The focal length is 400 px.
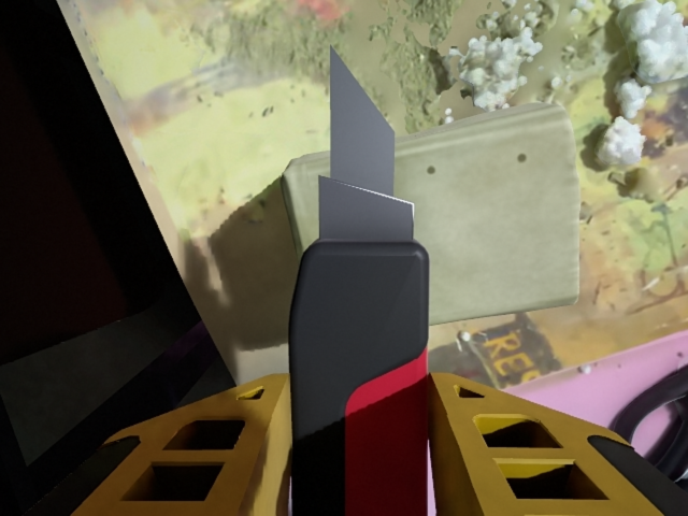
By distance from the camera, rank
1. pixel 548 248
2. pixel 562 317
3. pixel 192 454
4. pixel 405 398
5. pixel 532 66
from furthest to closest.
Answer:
1. pixel 562 317
2. pixel 532 66
3. pixel 548 248
4. pixel 405 398
5. pixel 192 454

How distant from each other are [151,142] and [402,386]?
0.19 m

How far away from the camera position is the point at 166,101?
0.20m

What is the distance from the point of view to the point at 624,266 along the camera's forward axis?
0.680ft

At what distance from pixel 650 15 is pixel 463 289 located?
0.15 meters

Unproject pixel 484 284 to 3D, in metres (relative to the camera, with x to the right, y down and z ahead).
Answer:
(0.046, 0.009, 0.131)

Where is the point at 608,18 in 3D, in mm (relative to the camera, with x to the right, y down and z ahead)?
(124, -112, 187)

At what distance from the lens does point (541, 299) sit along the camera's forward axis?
13.1cm

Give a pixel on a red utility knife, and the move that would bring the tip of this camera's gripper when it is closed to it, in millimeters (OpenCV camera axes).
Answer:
(337, 353), offset (-5, -9, -7)

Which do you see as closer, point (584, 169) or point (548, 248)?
point (548, 248)

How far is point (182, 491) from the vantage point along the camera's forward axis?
60 millimetres

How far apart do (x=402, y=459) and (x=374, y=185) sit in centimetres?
6.2

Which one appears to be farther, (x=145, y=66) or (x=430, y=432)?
(x=145, y=66)

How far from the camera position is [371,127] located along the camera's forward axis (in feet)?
0.28

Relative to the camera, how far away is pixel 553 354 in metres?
0.22

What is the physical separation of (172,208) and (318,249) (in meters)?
0.16

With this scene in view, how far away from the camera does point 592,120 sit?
0.20 metres

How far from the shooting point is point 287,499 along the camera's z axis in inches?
3.29
